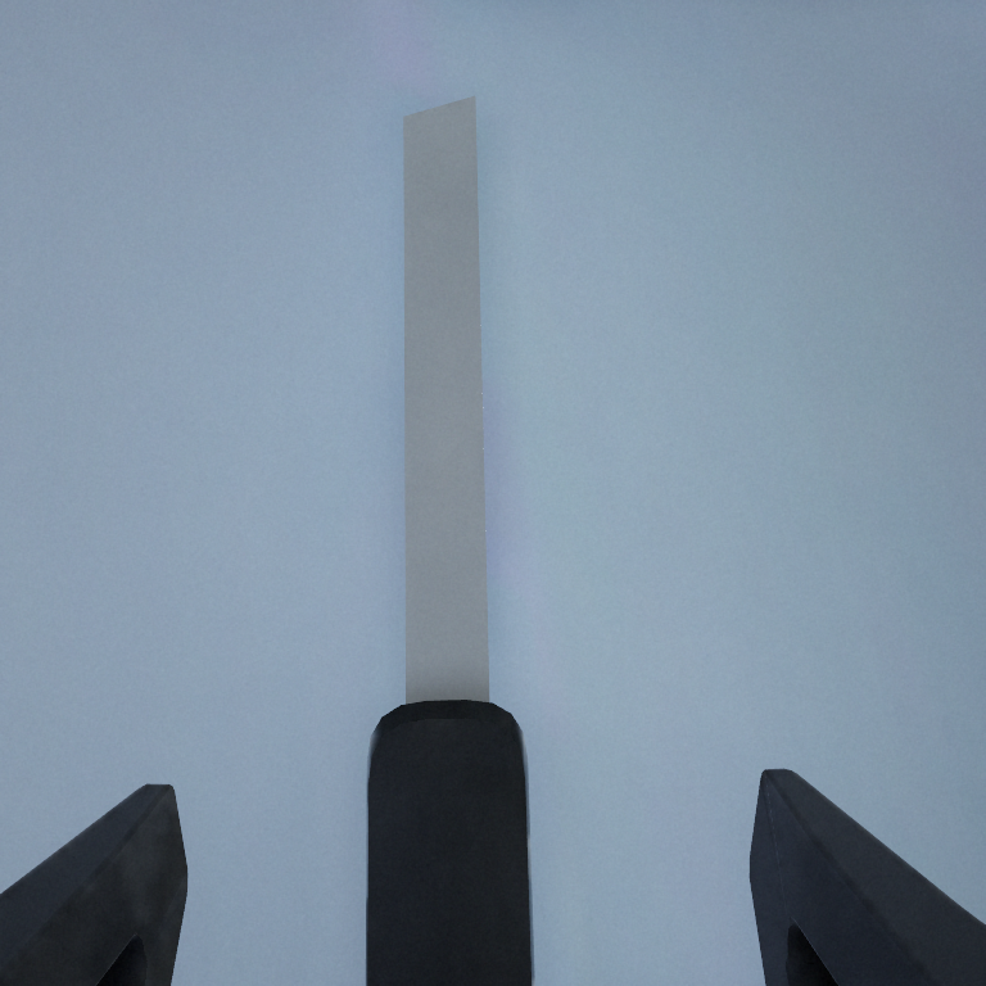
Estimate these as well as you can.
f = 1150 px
how much sideways and how much vertical for the gripper to target the point at column 451, row 320 Answer: Adjust 0.2 in left and 0.8 in up.
how much sideways and how much vertical for the gripper to target the point at column 406, row 937 Answer: Adjust 0.4 in left and 1.8 in down.
how much sideways and how much vertical for the gripper to target the point at column 444, row 367 Answer: Adjust 0.2 in left and 0.6 in up.
How far is it, along the gripper's heading, from the fingertips to the knife located at column 451, row 741? Answer: Estimated 1.7 in.
How far in front of the tool tip does the point at column 451, row 320 sit along the tool axis, ignoring sideways offset? Answer: Something like 3.8 in.
